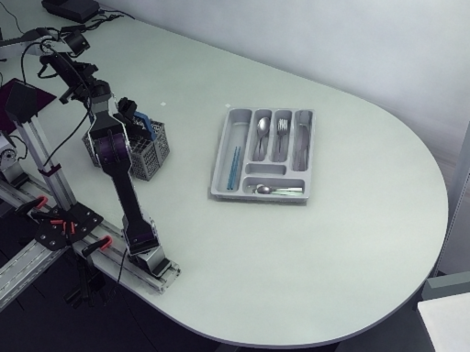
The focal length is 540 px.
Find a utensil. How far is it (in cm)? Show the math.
Location: (268, 190)
Edge pixels: (257, 189), (302, 189)
Span in the image = 302 - 257 = 45 px
True span ~ 13.2 cm
Distance from the camera = focal length * true span / span in the image = 540 * 13.2 / 45 = 158.4 cm
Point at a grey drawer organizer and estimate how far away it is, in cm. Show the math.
Location: (256, 174)
Edge pixels: (218, 150), (312, 156)
Span in the image = sqrt((312 - 218)**2 + (156 - 150)**2) = 94 px
True span ~ 28.7 cm
Distance from the camera = focal length * true span / span in the image = 540 * 28.7 / 94 = 164.9 cm
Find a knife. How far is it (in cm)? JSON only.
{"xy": [306, 137], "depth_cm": 172.2}
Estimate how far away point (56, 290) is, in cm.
231.0
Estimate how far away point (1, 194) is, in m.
1.69
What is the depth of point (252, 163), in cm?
161.4
